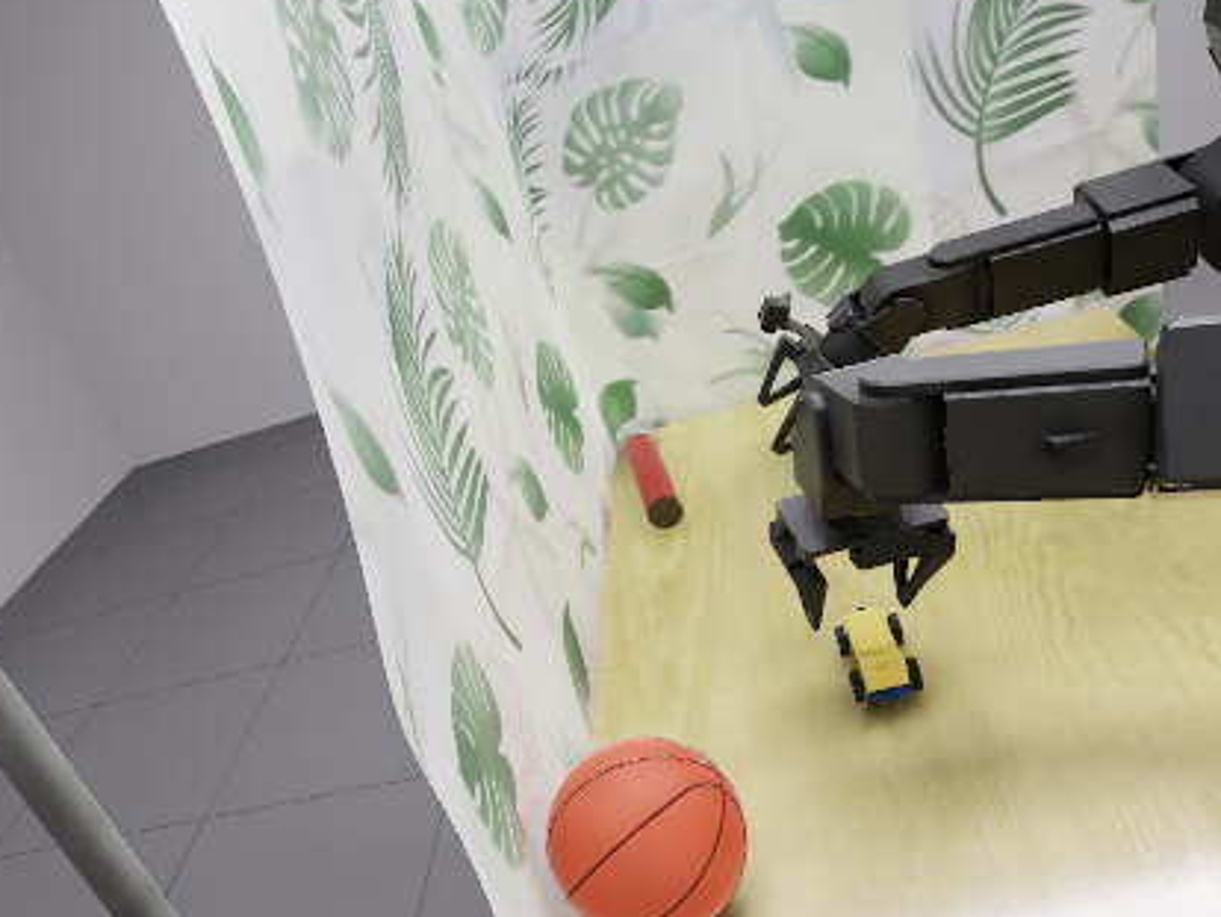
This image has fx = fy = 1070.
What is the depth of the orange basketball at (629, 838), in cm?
67.1
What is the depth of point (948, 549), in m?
0.743
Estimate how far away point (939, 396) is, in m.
0.614
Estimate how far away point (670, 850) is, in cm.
63.9
